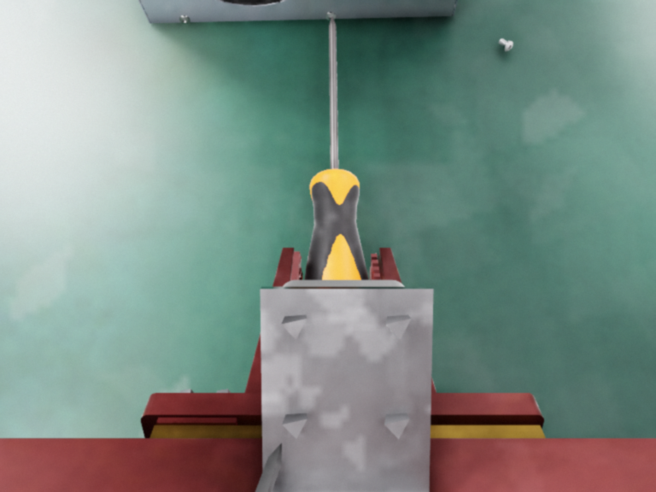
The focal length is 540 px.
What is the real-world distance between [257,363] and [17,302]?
0.487ft

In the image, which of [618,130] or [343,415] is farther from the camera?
[618,130]

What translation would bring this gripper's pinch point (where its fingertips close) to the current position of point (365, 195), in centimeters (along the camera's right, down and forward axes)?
(1.4, -3.3, 5.2)

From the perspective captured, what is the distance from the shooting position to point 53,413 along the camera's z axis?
0.213 m

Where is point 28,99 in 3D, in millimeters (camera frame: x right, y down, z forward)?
(-144, -71, 259)

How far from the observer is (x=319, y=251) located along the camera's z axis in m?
0.181

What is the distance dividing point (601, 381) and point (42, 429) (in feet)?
0.725

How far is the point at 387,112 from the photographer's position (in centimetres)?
25.2

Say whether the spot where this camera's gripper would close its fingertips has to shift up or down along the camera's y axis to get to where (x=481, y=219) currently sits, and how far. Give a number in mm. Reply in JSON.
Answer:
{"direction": "up", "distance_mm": 22}

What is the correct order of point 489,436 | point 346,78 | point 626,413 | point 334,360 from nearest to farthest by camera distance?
point 334,360
point 489,436
point 626,413
point 346,78

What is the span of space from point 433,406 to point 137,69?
225mm

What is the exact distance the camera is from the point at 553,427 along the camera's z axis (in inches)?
8.15

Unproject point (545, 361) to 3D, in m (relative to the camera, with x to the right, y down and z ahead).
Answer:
(0.087, 0.046, 0.215)

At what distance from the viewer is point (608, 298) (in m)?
0.222

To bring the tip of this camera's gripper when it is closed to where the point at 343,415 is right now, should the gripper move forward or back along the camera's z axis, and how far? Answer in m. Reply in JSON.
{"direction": "back", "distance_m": 0.101}

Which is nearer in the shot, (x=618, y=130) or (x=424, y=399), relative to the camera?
(x=424, y=399)

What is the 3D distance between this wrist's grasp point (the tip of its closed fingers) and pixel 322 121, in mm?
94

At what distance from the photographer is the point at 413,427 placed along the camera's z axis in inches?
3.39

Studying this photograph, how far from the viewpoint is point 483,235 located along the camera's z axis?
23.2cm

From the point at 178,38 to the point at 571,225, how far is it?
8.12 inches

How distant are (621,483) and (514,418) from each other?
0.072 ft

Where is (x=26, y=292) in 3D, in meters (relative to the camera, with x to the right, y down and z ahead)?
(-0.128, 0.020, 0.229)

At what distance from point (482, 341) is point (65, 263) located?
17.9 cm

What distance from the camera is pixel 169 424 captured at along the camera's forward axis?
10.9 centimetres

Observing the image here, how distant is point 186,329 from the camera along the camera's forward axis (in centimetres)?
22.2

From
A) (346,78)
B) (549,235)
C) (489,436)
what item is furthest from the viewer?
(346,78)
